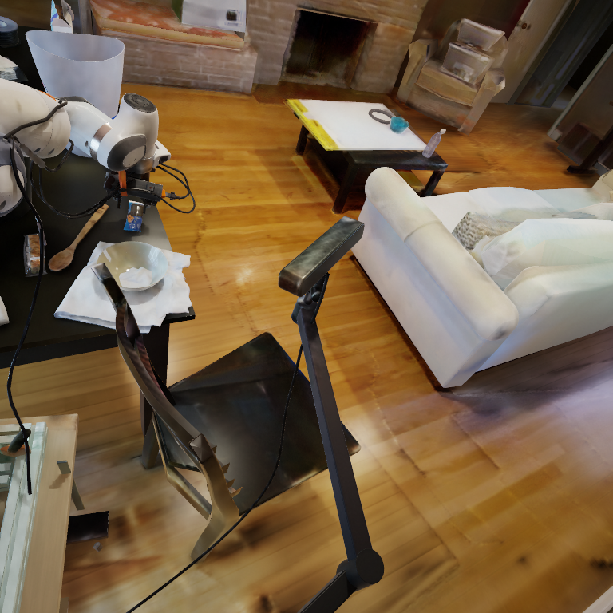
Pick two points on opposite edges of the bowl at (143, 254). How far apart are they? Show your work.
Physical span: about 14.6 cm
Edge pixels: (115, 243), (154, 284)
Apparent span = sqrt((154 - 115)^2 + (284 - 243)^2) = 57 px
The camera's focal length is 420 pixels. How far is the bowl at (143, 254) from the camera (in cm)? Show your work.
Depth = focal length * physical span / apparent span = 420 * 14.6 / 57 = 107.6 cm
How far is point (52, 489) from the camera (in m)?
0.767
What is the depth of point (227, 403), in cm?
129.1
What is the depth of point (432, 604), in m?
1.496
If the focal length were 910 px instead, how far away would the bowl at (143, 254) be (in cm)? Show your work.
Depth = focal length * physical span / apparent span = 910 * 14.6 / 57 = 233.1 cm
